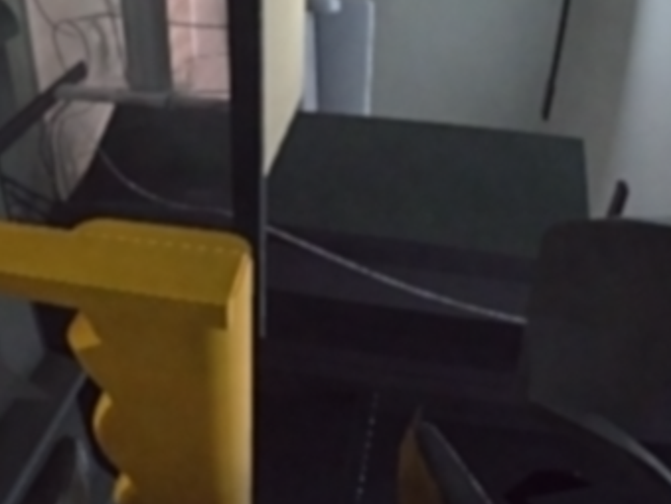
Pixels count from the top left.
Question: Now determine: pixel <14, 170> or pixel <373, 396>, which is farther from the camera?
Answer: Pixel <14, 170>

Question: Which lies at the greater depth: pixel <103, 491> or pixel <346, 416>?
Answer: Pixel <346, 416>

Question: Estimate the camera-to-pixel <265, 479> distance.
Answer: 1.32 metres

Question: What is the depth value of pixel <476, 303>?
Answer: 1.68 metres

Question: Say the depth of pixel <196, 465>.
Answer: 0.09 metres

